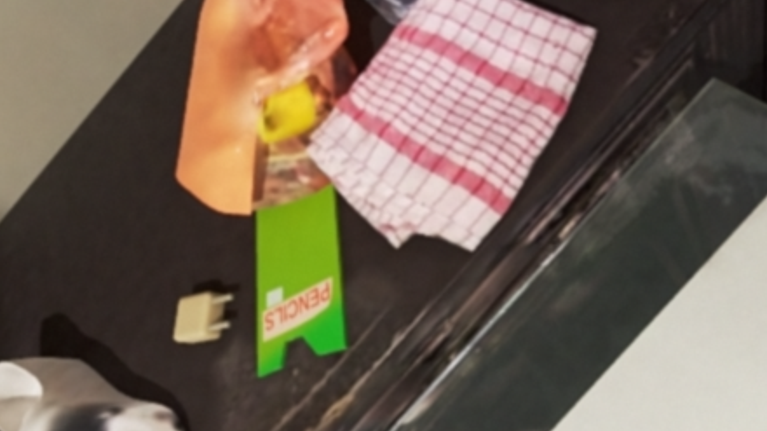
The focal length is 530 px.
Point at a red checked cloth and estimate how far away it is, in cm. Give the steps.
Location: (455, 47)
Opposite edges: (369, 222), (538, 7)
Size in the image = √((538 − 369)² + (222 − 7)²) = 273 px
Actual size ≈ 17.1 cm
Distance from the camera = focal length × actual size / size in the image = 530 × 17.1 / 273 = 33.2 cm
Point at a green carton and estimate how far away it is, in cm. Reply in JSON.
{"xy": [316, 309], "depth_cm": 34.8}
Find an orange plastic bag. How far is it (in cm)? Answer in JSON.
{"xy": [260, 47], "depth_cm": 33.7}
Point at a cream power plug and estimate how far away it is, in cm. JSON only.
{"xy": [206, 323], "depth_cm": 37.9}
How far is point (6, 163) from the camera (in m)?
0.674
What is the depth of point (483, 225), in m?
0.307
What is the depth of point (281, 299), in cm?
36.6
